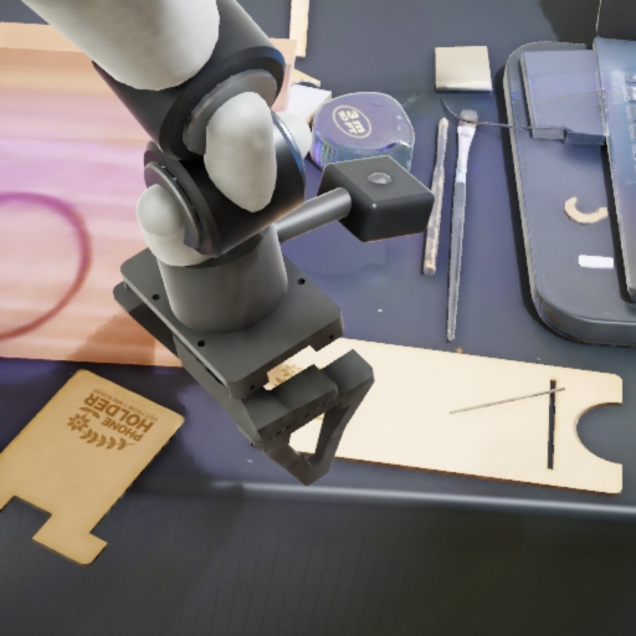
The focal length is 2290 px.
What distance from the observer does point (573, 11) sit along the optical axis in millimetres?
1521

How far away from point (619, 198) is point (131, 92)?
1.550 feet

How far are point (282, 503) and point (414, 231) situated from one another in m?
0.180

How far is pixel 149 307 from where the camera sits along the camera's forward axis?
1093 millimetres

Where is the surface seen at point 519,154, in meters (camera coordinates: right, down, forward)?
(0.122, -0.098, 1.379)

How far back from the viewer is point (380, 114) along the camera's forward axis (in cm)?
138.6

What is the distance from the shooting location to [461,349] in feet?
4.210

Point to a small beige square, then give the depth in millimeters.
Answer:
(470, 62), 1466 millimeters

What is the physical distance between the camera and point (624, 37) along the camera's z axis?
1.446 metres

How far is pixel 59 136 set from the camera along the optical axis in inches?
45.38

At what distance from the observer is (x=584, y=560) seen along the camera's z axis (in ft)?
4.059

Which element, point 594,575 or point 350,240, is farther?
point 350,240

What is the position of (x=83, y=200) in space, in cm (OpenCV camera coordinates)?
(-12.0, -6.0, 117.9)

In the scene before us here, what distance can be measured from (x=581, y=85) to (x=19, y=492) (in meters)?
0.462

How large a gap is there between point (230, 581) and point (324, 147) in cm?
27.4

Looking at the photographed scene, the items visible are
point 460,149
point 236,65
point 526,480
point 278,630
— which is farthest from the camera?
point 460,149

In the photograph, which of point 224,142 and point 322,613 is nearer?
point 224,142

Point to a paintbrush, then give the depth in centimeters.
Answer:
(463, 137), 140.9 centimeters

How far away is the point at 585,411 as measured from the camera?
1255 millimetres

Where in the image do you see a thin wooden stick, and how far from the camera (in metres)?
[436,178], 1.376 metres
